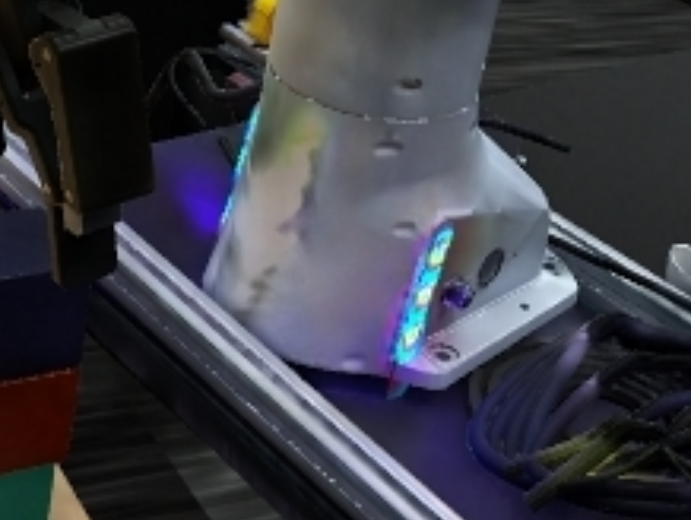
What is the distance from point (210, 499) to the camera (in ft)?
7.710

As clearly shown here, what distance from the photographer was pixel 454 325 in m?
0.890

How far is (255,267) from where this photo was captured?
2.793 ft

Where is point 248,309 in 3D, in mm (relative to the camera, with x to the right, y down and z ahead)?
(-51, 26, 857)

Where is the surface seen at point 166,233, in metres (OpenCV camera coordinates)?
(-0.108, -0.016, 0.969)

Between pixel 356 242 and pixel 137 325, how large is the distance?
5.59 inches

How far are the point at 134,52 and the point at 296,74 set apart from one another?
31.9cm

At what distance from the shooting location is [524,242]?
915 millimetres

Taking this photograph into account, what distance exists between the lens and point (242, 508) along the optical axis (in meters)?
2.346

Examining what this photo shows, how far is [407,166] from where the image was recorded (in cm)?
81.2

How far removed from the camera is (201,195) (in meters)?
1.017

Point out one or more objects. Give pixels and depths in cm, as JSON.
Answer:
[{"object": "dark blue block", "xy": [20, 305], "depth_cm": 63.7}]

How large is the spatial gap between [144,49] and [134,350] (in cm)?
159.4

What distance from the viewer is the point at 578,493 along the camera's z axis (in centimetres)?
79.7

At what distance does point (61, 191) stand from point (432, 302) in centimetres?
37.5
